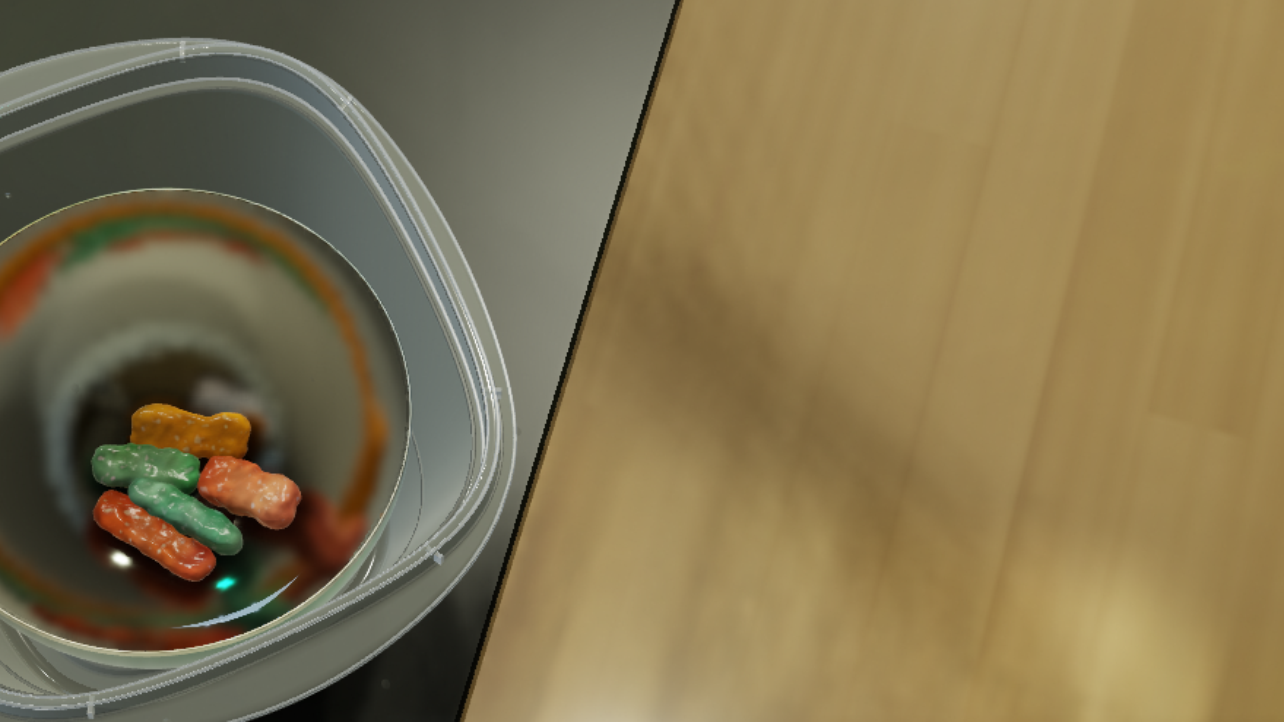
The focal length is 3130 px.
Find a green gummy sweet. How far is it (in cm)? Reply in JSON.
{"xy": [181, 465], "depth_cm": 80.1}
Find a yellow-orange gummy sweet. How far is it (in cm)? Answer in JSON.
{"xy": [221, 427], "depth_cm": 80.2}
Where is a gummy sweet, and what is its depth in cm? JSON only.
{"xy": [247, 485], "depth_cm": 79.4}
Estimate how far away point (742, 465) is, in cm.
161.1
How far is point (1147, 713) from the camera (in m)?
1.564
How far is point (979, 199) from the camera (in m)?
1.684
